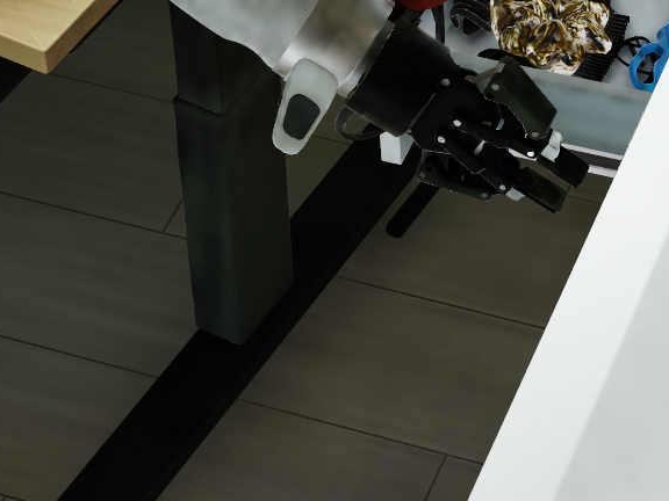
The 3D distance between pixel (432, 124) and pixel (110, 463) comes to 86 cm.
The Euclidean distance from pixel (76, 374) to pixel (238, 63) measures 50 cm.
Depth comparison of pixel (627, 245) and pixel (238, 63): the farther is pixel (238, 63).
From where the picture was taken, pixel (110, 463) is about 279 cm away.
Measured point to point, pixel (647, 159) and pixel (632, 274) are 11 cm apart.
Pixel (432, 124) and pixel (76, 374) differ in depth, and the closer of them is pixel (432, 124).
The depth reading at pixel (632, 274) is 186 cm.
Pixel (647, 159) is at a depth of 193 cm.
